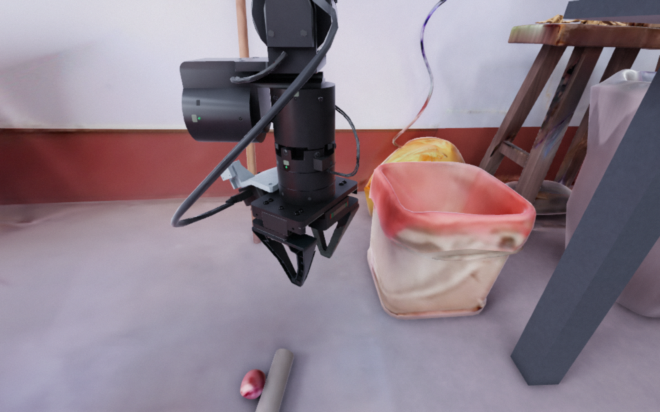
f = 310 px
What is the width of the square bin?
Close to 0.24 m.
Based on this photo, what's the distance between the grey tube @ (x=277, y=379) and the cable @ (x=407, y=127)?
Around 0.59 m, point to point.
